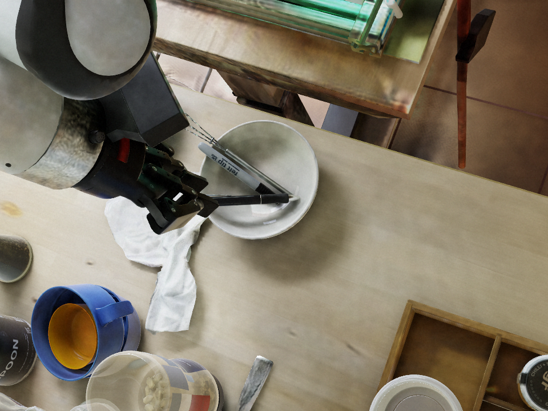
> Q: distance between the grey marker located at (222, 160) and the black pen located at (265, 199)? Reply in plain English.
The grey marker located at (222, 160) and the black pen located at (265, 199) are 0.069 meters apart.
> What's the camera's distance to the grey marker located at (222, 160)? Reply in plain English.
The grey marker located at (222, 160) sits 0.890 meters from the camera.
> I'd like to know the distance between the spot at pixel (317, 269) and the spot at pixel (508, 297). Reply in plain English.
A straight line from the spot at pixel (317, 269) to the spot at pixel (508, 297) would be 0.212 meters long.
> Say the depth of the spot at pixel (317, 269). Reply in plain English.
The spot at pixel (317, 269) appears at a camera distance of 0.885 meters.
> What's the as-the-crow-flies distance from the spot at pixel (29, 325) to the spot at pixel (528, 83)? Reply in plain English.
Measured in 3D, the distance from the spot at pixel (29, 325) to the spot at pixel (528, 83) is 1.311 meters.
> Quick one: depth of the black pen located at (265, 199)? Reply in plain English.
The camera sees the black pen located at (265, 199) at a depth of 0.883 meters.
